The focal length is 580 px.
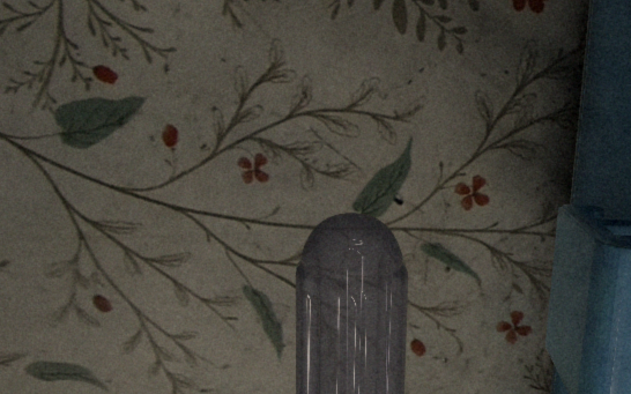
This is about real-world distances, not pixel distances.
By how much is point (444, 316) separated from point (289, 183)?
86 millimetres

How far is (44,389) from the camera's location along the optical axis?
23.9cm

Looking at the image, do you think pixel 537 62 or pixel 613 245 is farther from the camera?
pixel 537 62

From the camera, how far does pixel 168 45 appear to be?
215 mm

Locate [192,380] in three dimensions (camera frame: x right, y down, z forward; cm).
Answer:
(-5.1, 7.6, 24.2)

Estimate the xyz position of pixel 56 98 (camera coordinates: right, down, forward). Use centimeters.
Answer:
(-9.4, -3.6, 21.7)

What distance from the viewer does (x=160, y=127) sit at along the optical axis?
22.1 cm

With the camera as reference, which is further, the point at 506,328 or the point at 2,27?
the point at 506,328

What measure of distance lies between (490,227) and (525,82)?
0.193 ft

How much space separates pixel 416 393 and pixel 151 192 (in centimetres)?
13.9

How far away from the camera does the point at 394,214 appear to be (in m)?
0.233

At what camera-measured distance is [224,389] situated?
0.243 m

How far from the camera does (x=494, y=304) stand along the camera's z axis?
0.243 meters

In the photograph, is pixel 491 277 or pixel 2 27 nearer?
pixel 2 27

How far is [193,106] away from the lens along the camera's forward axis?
0.220 metres

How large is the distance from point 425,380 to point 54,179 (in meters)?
0.170

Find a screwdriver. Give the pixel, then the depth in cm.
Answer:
(351, 386), 8.0 cm

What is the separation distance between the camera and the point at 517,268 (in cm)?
24.0
